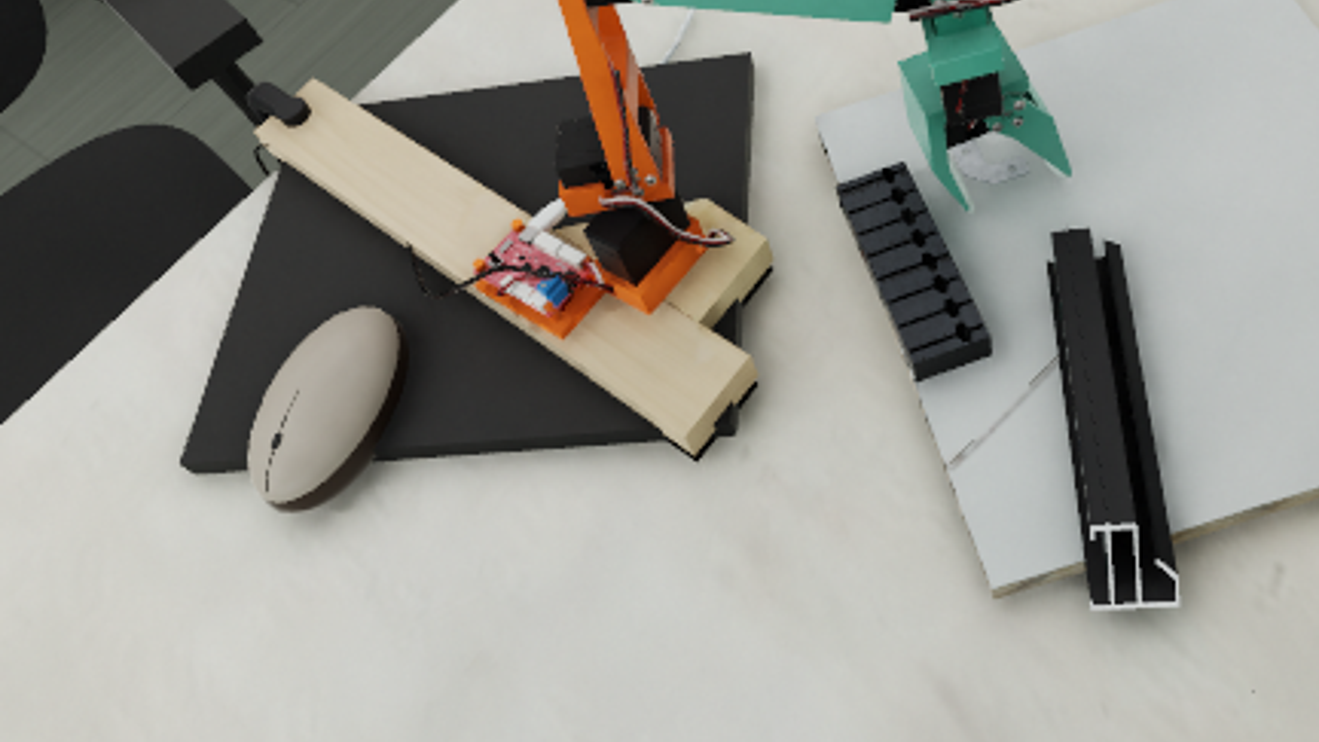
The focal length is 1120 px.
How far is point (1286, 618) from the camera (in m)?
0.449
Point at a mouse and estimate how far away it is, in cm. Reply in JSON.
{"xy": [334, 395], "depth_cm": 55.0}
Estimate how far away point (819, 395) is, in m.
0.545
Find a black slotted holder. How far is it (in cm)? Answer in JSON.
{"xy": [926, 322], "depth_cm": 51.6}
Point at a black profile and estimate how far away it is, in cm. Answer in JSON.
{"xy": [1097, 398], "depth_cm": 46.9}
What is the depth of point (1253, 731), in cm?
42.9
